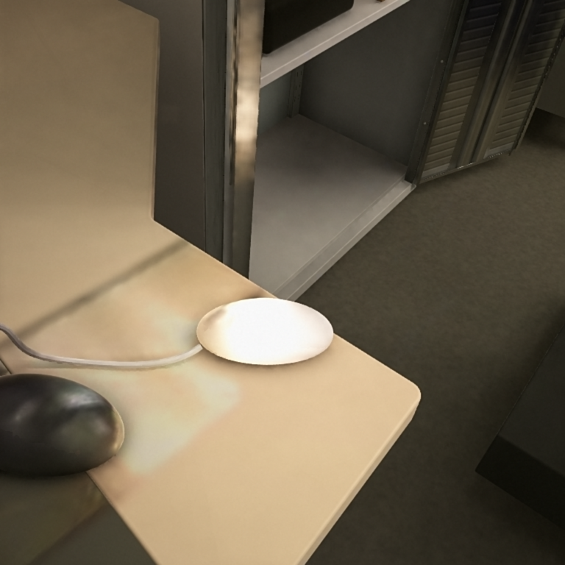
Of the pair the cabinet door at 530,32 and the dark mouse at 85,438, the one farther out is the cabinet door.
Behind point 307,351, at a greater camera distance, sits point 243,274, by 171 mm.
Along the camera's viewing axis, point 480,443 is 1360 mm out.
